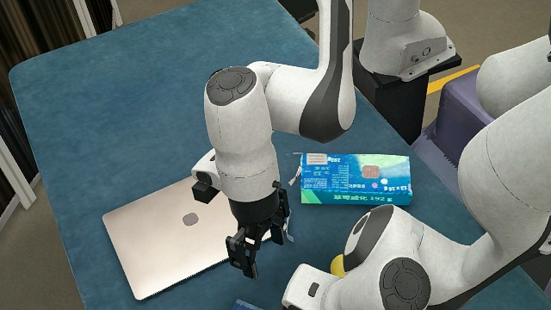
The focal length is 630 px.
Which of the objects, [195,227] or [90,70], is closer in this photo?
[195,227]

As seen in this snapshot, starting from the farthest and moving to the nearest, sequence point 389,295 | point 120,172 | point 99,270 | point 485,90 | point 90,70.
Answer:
point 90,70
point 120,172
point 99,270
point 485,90
point 389,295

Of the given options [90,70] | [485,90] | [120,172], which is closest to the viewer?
[485,90]

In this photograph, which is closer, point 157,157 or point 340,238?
point 340,238

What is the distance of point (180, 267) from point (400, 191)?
431mm

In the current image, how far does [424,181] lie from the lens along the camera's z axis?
1250mm

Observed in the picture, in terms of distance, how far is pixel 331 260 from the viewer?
1.146 meters

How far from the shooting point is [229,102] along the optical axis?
808 mm

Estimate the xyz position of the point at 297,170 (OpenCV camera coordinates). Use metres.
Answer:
(0.045, 0.033, 1.292)

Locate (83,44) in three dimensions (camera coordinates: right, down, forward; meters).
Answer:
(-0.495, -0.284, 1.624)

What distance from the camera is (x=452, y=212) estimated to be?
1197mm

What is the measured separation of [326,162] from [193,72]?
1.503 ft

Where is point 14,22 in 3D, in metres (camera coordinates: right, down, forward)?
(-0.809, -0.409, 1.955)

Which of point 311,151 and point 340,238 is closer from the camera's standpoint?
point 340,238

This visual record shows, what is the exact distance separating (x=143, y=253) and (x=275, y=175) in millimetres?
394

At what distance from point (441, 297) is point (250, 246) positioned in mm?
294

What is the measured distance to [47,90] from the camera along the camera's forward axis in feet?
4.965

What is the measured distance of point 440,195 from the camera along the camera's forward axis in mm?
1224

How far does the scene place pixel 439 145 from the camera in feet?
4.912

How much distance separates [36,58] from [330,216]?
888 mm

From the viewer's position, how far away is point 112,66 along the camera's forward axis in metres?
1.556

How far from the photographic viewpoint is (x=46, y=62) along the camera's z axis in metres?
1.586

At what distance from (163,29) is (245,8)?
8.87 inches
